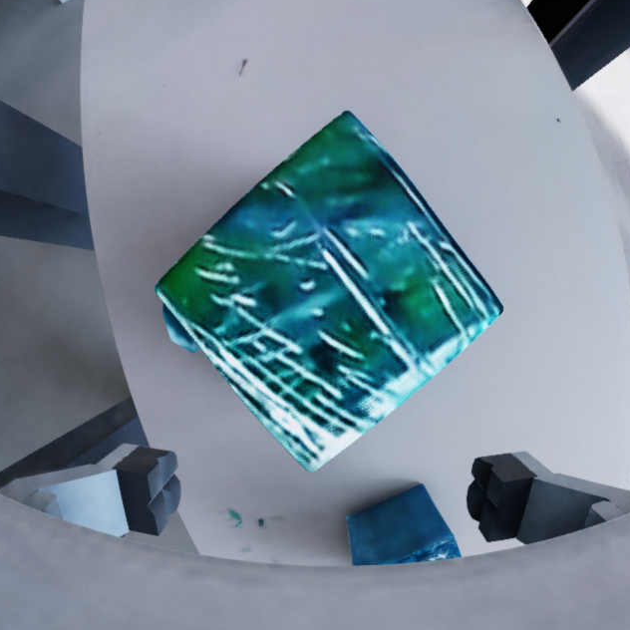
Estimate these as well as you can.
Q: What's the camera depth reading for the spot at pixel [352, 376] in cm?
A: 11.2 centimeters
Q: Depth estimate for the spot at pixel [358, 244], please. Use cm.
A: 11.0 centimeters
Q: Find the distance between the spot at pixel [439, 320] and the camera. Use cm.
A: 11.1 centimeters
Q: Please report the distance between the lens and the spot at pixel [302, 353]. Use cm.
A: 11.2 centimeters
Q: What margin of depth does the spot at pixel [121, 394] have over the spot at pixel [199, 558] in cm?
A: 92.9 centimeters
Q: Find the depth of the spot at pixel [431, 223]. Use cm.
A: 10.9 centimeters
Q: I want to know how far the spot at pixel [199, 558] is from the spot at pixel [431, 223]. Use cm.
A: 10.7 centimeters
